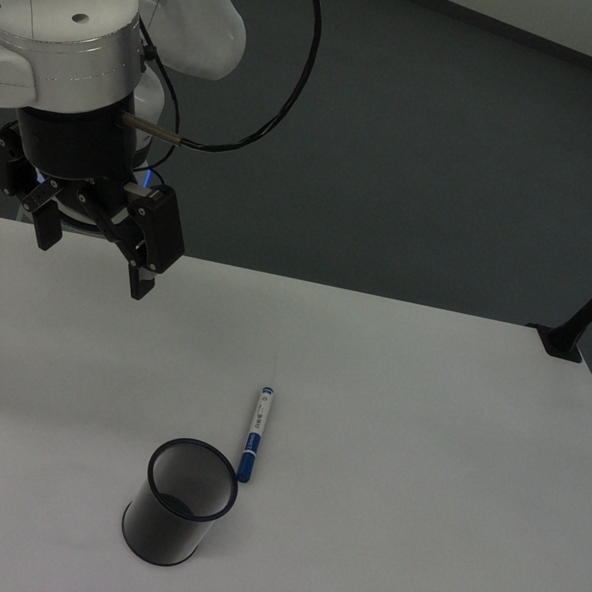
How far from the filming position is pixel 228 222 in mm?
2554

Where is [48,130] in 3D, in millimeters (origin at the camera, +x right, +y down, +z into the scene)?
(-152, -102, 522)

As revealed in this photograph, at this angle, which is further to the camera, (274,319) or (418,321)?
(418,321)

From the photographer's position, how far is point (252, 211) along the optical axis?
2.65m

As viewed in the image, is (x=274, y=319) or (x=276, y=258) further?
(x=276, y=258)

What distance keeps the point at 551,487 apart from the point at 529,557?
5.52 inches

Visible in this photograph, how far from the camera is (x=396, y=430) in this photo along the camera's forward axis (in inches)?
44.30

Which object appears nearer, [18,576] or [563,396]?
[18,576]

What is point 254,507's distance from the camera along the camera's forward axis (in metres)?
0.94

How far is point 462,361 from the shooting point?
1292 mm

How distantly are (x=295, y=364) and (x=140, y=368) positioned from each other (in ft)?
0.72

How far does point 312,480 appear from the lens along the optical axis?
1005mm

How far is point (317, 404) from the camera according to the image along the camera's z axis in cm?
109.6

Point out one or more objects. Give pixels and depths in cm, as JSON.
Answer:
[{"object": "pen holder", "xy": [184, 514], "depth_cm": 78.0}]

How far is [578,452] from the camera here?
4.140 feet

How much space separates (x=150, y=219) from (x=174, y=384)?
0.49 metres

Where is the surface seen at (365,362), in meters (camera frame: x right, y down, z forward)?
(0.097, 0.094, 1.192)

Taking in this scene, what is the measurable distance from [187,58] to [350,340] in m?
0.45
